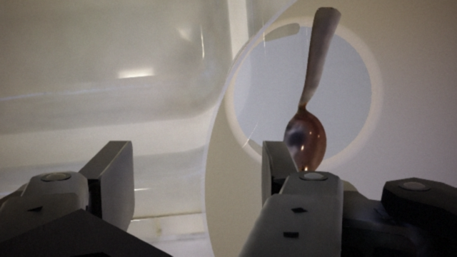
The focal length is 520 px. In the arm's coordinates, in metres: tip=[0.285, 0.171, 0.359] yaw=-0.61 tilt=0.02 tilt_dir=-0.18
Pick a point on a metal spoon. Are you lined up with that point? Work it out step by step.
Metal spoon: at (307, 155)
Spot straight below the gripper: (213, 66)
Error right in the image ≈ 0.065 m
Error up in the image ≈ -0.045 m
Image right, in the arm's axes = (cos(yaw), sin(yaw)) = (cos(-0.61), sin(-0.61)) = (0.820, -0.573)
Image up, in the arm's axes = (-sin(yaw), cos(yaw)) = (0.573, 0.820)
Move = error right × image right + error up × image up = 0.065 × (0.820, -0.573) + (-0.045) × (0.573, 0.820) = (0.028, -0.074) m
Goal = tip + move = (0.285, 0.171) + (0.028, -0.074) = (0.313, 0.097) m
Length of the move = √(0.028² + (-0.074)²) = 0.079 m
Lined up (within 0.02 m)? 0.079 ≥ 0.02, so no
